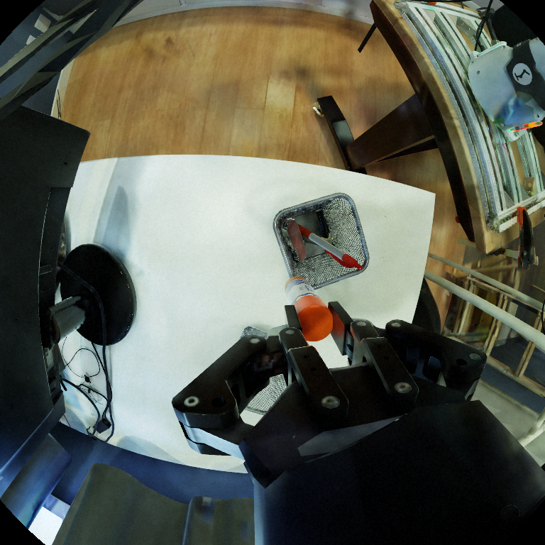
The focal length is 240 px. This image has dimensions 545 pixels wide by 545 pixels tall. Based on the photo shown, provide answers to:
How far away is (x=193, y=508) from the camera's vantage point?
1.047 ft

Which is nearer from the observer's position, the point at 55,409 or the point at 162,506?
the point at 55,409

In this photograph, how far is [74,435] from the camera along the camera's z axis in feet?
1.551

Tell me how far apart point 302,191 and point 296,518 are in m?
0.377

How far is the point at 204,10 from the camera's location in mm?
783

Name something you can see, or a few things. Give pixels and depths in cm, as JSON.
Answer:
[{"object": "black adapter", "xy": [101, 425], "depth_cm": 44.7}, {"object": "grey mesh organiser", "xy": [309, 216], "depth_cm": 36.8}, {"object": "white cylindrical container", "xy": [293, 285], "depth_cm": 22.1}, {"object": "red pocket knife", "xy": [294, 240], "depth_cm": 32.0}, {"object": "black cable", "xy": [58, 265], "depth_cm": 28.2}]

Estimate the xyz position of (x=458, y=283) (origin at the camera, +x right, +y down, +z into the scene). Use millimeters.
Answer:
(1135, 67, 1188)

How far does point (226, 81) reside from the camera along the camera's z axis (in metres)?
0.923

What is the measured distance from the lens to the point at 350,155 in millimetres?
857

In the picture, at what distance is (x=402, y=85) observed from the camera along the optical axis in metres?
0.932

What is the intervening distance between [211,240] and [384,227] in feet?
0.938

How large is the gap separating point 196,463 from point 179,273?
52.9cm

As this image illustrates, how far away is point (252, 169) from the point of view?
1.154ft

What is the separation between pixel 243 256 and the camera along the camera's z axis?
0.381 metres

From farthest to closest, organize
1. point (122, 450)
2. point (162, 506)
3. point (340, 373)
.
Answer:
1. point (122, 450)
2. point (162, 506)
3. point (340, 373)

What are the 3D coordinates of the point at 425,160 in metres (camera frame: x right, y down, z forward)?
(0.816, -0.597, 1.033)

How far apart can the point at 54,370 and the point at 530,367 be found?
2.285m

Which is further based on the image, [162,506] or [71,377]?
[71,377]
